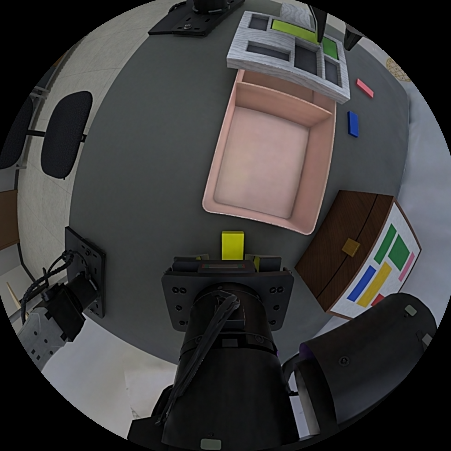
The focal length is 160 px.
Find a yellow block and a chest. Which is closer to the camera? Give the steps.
Yellow block: pixel (228, 243), depth ≈ 21.2 cm
Chest: pixel (344, 254), depth ≈ 14.5 cm
Depths: 14.5 < 21.2
Answer: chest
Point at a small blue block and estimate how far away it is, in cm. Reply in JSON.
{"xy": [353, 125], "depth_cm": 16.7}
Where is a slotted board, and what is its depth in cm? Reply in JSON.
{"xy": [272, 59], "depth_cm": 9.3}
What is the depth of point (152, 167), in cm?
20.5
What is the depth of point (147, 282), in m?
0.250
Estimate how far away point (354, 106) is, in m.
0.163
